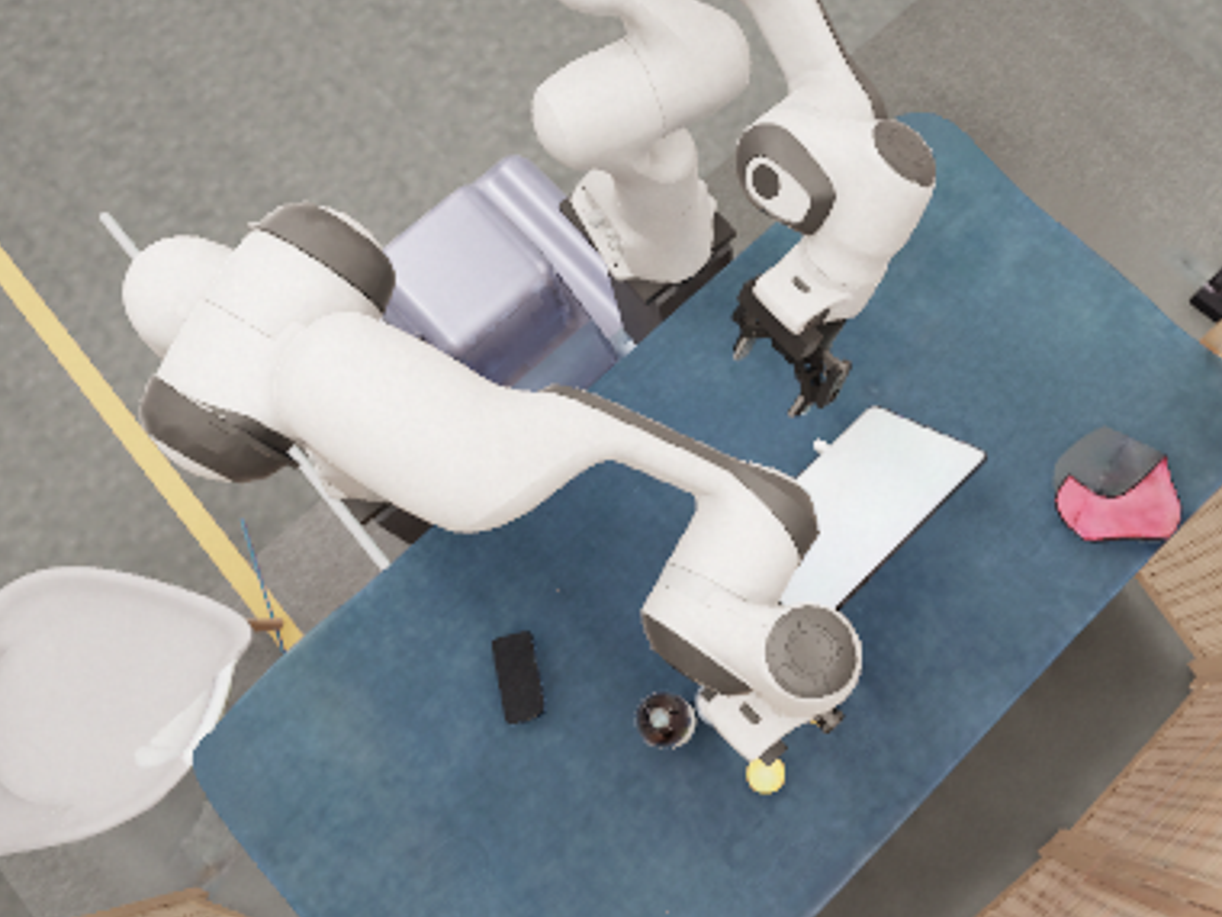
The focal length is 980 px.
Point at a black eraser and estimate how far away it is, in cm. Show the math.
Pixel: (516, 664)
Endpoints: (511, 634), (527, 720)
Apparent span = √((527 − 511)² + (720 − 634)²) = 87 px
Actual span ≈ 11.3 cm
Distance = focal length × actual span ÷ apparent span = 980 × 11.3 ÷ 87 = 127.3 cm
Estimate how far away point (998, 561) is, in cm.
131.1
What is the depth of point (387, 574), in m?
1.318
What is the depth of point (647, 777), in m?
1.251
